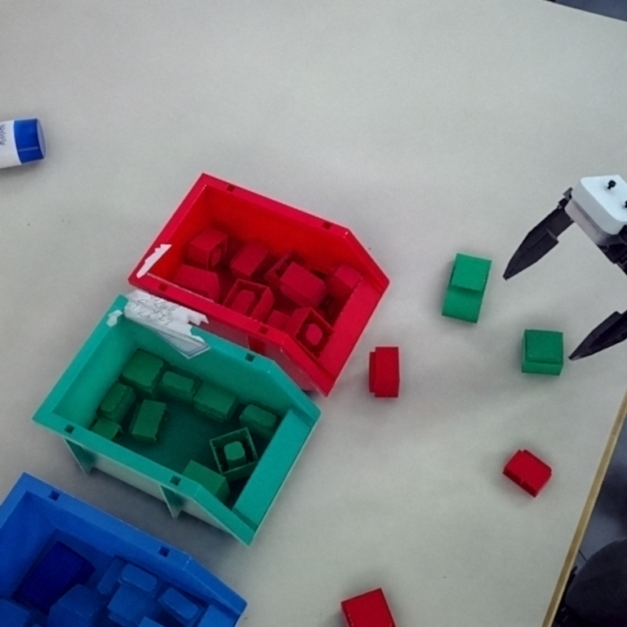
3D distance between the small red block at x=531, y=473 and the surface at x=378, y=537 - 5.0 inches
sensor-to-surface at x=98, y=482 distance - 30.4 inches
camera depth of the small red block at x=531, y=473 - 29.5 inches
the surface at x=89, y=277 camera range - 34.4 inches
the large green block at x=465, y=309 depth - 32.6 inches
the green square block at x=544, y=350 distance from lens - 31.3 inches
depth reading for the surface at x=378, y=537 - 29.3 inches
